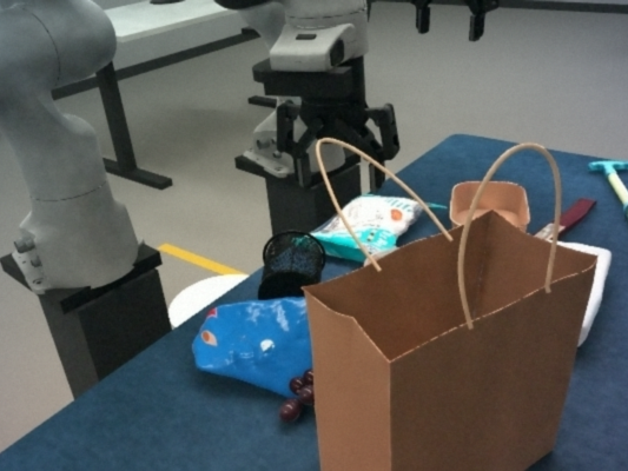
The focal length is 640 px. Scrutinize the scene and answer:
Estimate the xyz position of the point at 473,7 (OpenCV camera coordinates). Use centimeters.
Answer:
(23.0, -33.0, 92.1)

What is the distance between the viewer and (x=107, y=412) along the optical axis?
741 millimetres

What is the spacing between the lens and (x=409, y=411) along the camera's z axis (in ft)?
1.48

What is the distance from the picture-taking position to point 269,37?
3.711 feet

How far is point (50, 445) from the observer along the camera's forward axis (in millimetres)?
704

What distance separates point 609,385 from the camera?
709 millimetres

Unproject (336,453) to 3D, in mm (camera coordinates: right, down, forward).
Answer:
(20, 192, 562)

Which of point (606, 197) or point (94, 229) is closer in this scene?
point (94, 229)

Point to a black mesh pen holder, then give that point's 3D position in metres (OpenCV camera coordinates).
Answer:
(282, 287), at (-0.041, 0.068, 0.837)

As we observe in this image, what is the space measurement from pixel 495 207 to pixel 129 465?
70.7cm

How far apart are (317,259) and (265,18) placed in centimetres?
45.4

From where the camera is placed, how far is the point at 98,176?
0.92 meters

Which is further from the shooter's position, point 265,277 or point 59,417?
point 265,277

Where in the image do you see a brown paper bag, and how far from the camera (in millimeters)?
(410, 409), 449 millimeters

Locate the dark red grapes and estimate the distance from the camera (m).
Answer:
(306, 383), 0.704 m

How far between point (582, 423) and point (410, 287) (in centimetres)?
26.4

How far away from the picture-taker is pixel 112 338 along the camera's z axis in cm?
99.1

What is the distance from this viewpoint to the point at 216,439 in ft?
2.27

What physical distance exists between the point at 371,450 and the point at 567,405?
30.4cm

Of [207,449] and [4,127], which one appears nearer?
[207,449]
